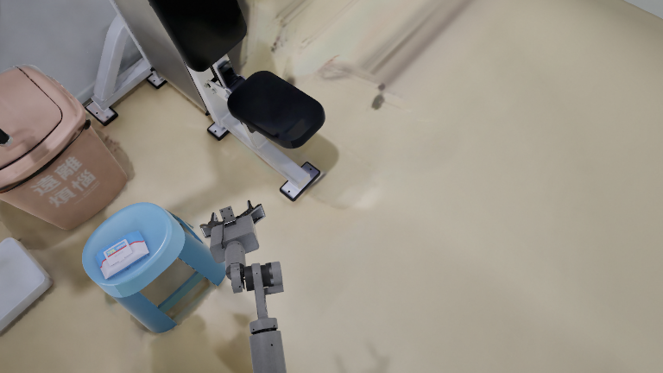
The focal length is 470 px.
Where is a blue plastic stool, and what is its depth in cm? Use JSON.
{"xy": [164, 249], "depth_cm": 164.8}
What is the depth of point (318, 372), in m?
1.861
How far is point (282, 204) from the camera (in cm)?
218.7
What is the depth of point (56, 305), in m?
2.024
